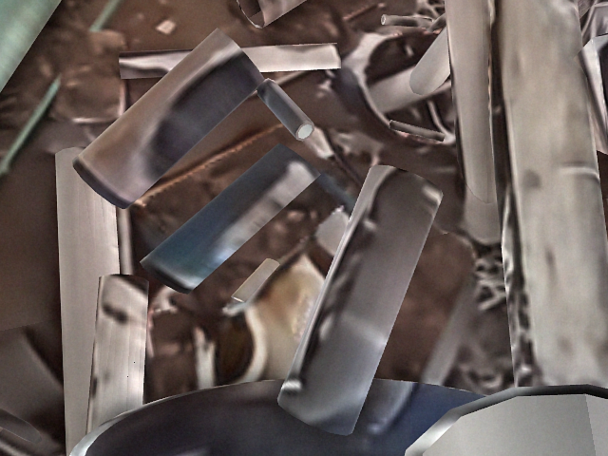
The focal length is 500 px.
Which one is farther, camera-wise: the long narrow strip at (271, 53) or the long beige pipe at (552, 300)? Answer in a sentence.
=> It's the long narrow strip.
What's the depth of the surface at (508, 305) in this frame? Tell me briefly.
=> Close to 23.7 cm.
camera to the surface at (378, 425) distance pls
Tell me briefly.
=> Estimated at 22.5 cm.
what depth is the surface at (530, 364) at
Tell me briefly.
=> Close to 21.9 cm.
Depth estimate for the surface at (278, 13), please. Tell me briefly.
=> Estimated at 27.4 cm.
Estimate the distance between the camera and the surface at (243, 408). Tell me briefly.
=> 22.3 cm.
What is the depth value of the surface at (568, 202)? Tell me briefly.
=> Estimated at 21.7 cm.
What is the distance between the surface at (577, 297) and the long beige pipe at (552, 300), measured point to point? Tell me briefly.
=> Looks like 1.0 cm.
